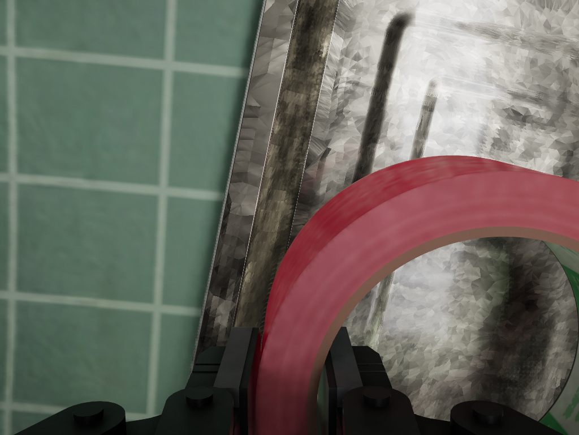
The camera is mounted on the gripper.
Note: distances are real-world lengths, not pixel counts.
I'd like to know the distance between pixel (293,102) and pixel (270,210).
Answer:
3.3 centimeters
What's the camera depth reading for pixel (237,231)?
Answer:
18.0 centimeters
How far off is pixel (483,50) from pixel (237,231)?
Answer:
9.2 centimeters
What's the spatial distance between pixel (227,307) and pixel (215,289)?
Answer:
0.6 centimeters
